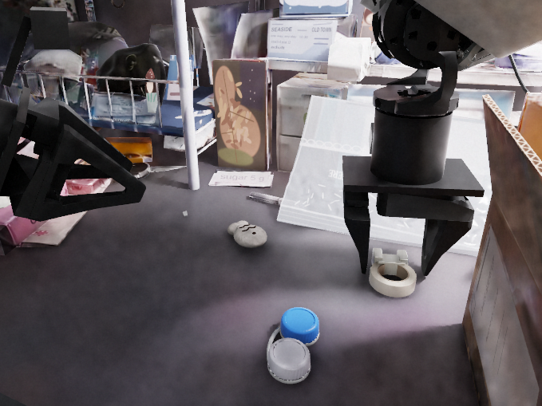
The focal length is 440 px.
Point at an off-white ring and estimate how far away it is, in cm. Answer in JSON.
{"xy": [377, 269], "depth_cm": 39.1}
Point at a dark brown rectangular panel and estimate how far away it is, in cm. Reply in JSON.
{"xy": [251, 145], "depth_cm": 61.5}
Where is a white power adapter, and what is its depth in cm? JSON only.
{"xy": [346, 58], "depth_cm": 48.6}
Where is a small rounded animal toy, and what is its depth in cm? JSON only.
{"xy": [254, 235], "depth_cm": 43.9}
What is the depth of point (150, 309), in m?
0.374
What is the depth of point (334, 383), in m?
0.300
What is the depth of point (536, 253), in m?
0.196
